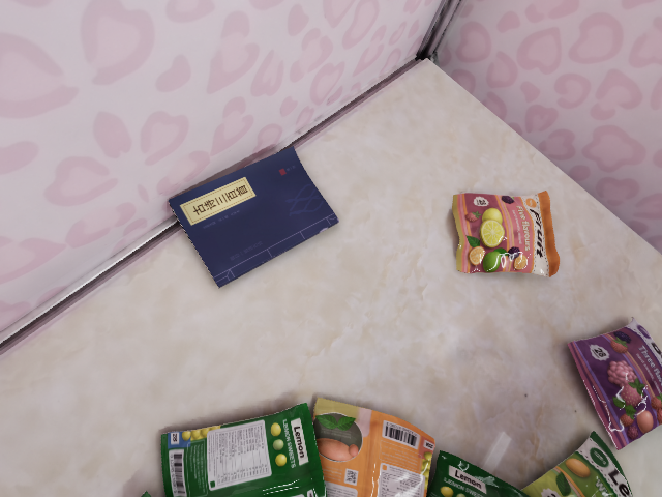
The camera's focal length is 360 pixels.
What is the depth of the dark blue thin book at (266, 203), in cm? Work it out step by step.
Physical size: about 18.3 cm
Edge pixels: (192, 245), (311, 179)
Apparent size = sqrt((311 - 192)^2 + (245 - 179)^2) = 136 px
Depth = focal length * physical size / apparent size = 360 * 18.3 / 136 = 48.4 cm
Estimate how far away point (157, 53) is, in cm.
30.0
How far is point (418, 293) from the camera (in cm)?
49.4
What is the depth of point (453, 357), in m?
0.470
